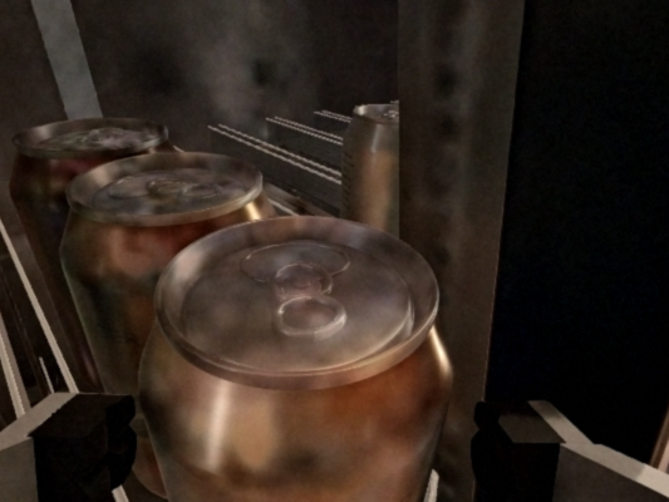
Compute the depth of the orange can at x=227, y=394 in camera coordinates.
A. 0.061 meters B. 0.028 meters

A

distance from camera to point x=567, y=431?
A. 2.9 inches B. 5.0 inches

A

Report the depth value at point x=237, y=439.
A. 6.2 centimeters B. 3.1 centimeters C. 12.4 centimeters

A

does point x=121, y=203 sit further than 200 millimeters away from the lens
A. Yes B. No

B

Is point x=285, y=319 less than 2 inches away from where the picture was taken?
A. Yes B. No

B

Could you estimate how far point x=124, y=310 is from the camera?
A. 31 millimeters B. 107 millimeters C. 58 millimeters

B

